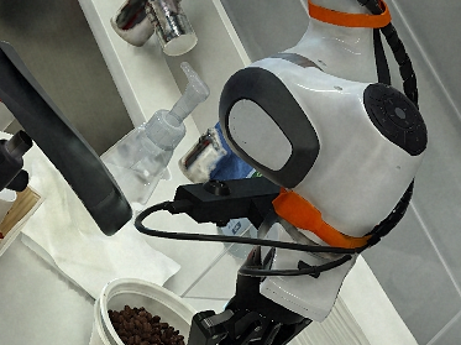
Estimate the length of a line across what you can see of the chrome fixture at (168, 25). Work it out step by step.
Actual span: about 4.2 cm
Edges: (155, 32), (187, 17)
Span in the image = sqrt((187 - 155)^2 + (32 - 17)^2) = 35 px
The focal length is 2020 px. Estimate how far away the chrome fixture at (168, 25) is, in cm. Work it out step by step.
Depth = focal length * actual span / span in the image = 2020 * 4.2 / 35 = 242.4 cm
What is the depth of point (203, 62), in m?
2.471
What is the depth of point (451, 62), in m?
2.178
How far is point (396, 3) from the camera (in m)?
2.260
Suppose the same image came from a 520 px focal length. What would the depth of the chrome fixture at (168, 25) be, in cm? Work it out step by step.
Depth = focal length * actual span / span in the image = 520 * 4.2 / 35 = 62.4 cm
